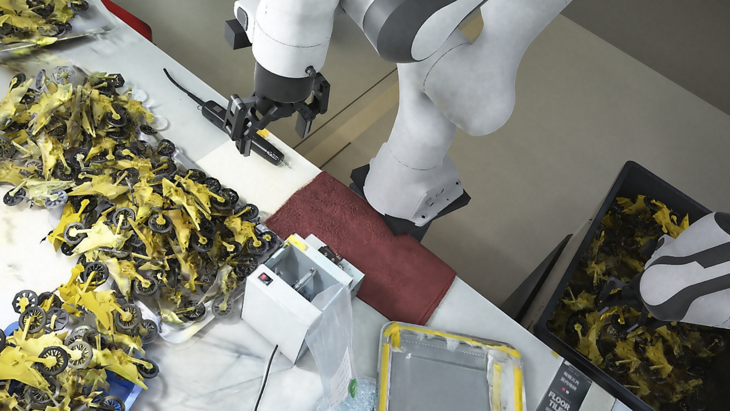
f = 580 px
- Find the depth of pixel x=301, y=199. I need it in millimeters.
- 1167 millimeters.
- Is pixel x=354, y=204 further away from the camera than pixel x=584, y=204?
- No.
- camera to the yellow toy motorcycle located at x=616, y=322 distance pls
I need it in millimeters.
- 1166 millimeters.
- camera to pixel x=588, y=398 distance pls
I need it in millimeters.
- 1055 millimeters.
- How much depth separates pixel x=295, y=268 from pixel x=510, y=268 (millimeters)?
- 1173 millimeters.
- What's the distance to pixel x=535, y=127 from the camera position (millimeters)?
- 2651 millimeters.
